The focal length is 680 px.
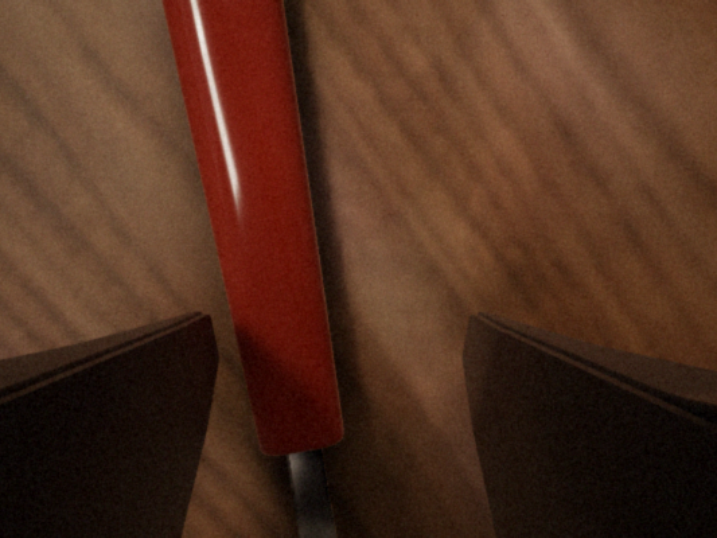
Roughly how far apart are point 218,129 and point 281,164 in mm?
12

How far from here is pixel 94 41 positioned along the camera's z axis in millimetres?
123

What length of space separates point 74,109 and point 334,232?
5.2 centimetres

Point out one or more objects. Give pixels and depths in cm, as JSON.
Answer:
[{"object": "red handled utensil", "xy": [245, 63], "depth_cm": 11.0}]

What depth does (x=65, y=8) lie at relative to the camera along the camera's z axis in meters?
0.122

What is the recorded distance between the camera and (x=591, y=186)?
0.129 meters

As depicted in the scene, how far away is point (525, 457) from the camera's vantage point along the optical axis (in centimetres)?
7.9

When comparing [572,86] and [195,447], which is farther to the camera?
[572,86]

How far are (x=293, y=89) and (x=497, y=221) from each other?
4.5 cm

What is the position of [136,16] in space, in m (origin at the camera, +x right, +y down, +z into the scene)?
(-0.040, -0.046, 0.123)

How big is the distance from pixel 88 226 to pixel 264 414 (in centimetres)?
4.8

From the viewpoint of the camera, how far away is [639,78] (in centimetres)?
12.7

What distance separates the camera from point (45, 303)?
0.416 feet

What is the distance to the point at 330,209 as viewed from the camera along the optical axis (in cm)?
12.7

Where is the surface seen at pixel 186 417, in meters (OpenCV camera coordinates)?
(-0.024, 0.020, 0.093)

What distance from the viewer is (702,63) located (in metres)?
0.128
